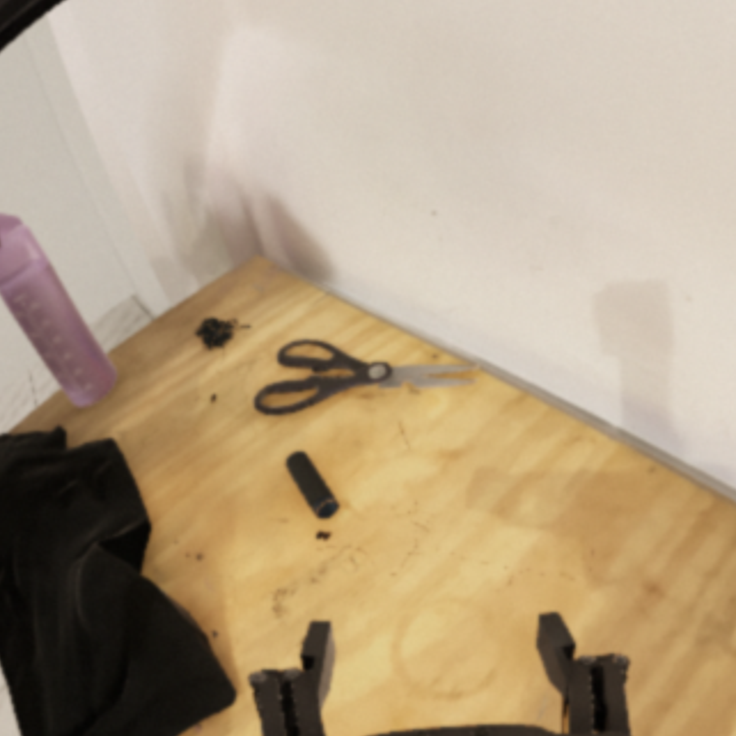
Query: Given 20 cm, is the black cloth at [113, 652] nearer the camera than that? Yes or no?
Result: no
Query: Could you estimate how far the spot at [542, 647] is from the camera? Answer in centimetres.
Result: Looks like 15.1 cm.
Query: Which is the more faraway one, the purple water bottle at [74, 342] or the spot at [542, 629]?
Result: The purple water bottle at [74, 342] is further.
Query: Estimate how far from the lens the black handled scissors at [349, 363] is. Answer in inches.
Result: About 19.3 in from the camera.
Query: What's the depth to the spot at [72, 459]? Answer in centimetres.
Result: I'd say 48.8 cm.
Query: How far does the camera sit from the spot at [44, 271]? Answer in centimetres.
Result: It's about 48.3 cm away.
